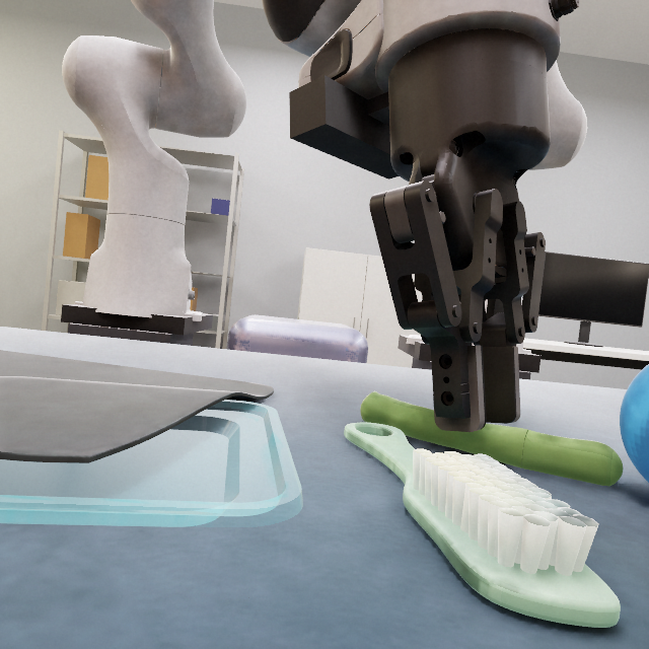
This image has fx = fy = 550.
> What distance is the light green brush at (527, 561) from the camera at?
about 0.125m
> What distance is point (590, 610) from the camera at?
about 0.113m
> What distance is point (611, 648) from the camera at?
about 0.109m
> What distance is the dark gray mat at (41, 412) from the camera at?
about 0.191m
